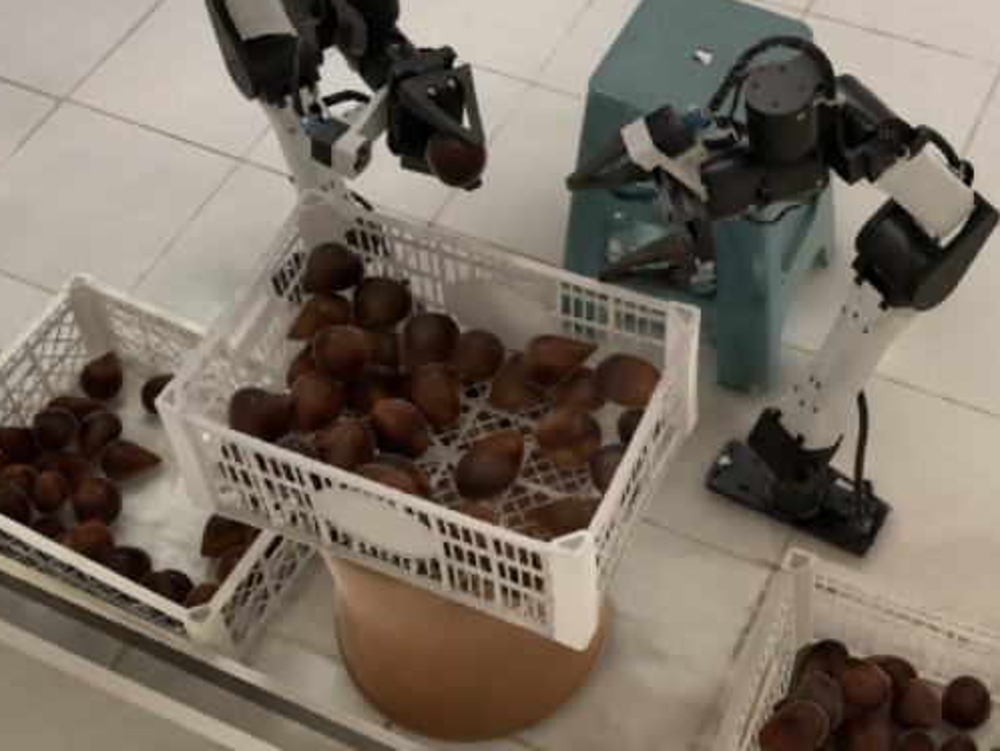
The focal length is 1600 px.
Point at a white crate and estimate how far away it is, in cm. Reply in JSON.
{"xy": [559, 569], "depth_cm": 126.0}
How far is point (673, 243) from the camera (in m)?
1.290
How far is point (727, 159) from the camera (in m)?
1.328
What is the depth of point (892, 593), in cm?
158.3
